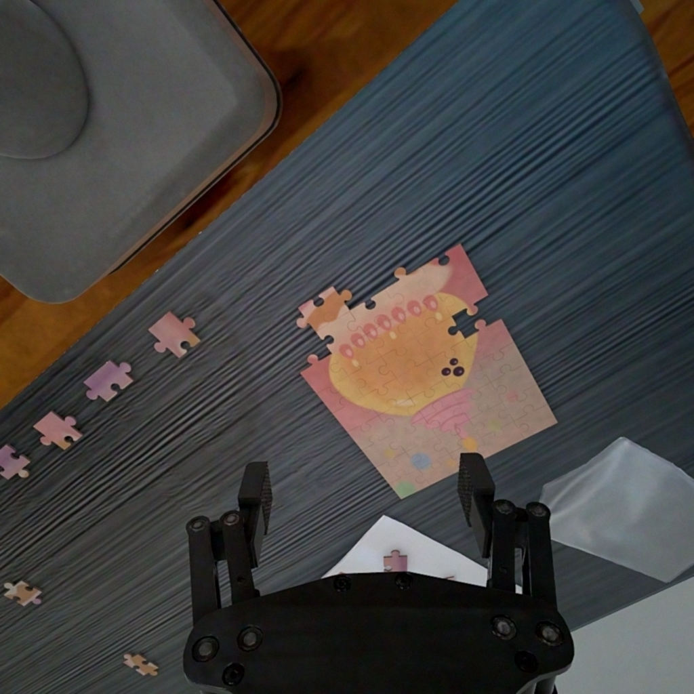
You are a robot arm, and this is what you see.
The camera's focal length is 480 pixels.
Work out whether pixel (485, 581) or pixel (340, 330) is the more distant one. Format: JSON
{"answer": "pixel (485, 581)"}
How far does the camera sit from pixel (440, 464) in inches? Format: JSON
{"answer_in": 11.2}
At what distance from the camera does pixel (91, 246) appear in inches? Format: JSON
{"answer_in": 26.8}
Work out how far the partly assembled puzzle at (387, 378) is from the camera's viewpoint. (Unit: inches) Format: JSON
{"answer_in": 10.2}
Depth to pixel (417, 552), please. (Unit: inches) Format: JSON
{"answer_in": 12.6}
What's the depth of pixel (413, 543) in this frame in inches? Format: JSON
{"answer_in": 12.4}
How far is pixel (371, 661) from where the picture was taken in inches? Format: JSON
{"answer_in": 4.3}
